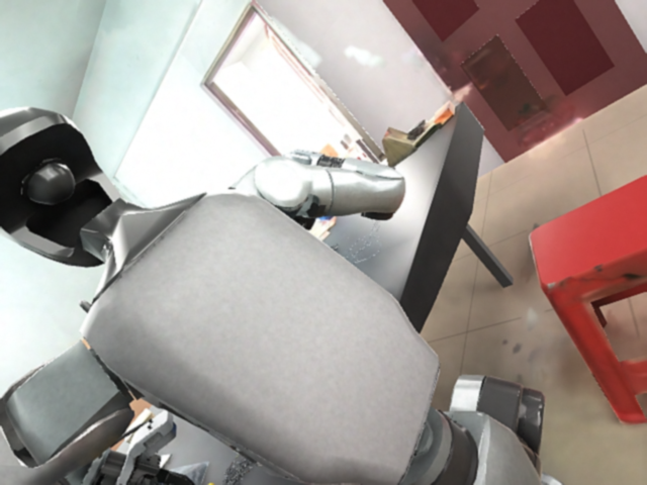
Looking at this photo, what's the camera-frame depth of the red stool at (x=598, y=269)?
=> 32 inches
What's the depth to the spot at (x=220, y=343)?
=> 11 inches
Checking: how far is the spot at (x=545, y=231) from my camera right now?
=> 41 inches
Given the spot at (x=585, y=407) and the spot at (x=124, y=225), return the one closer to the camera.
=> The spot at (x=124, y=225)
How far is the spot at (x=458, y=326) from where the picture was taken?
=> 68 inches
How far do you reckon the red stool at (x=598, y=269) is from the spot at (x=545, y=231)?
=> 9 inches
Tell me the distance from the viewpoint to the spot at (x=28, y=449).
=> 11 inches
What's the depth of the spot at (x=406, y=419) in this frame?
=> 13 inches
